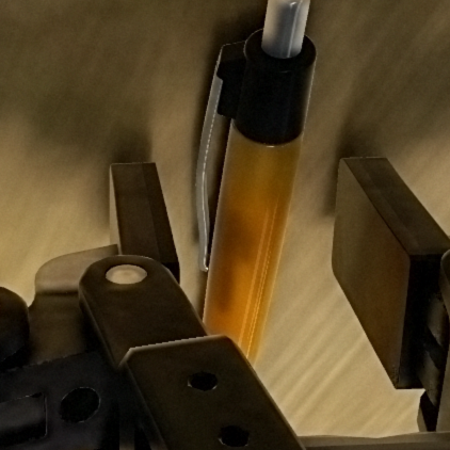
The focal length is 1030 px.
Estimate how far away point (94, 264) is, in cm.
12.9
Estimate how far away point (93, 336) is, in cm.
12.1
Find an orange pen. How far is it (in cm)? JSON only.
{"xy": [276, 85], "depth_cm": 14.7}
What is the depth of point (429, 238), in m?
0.141
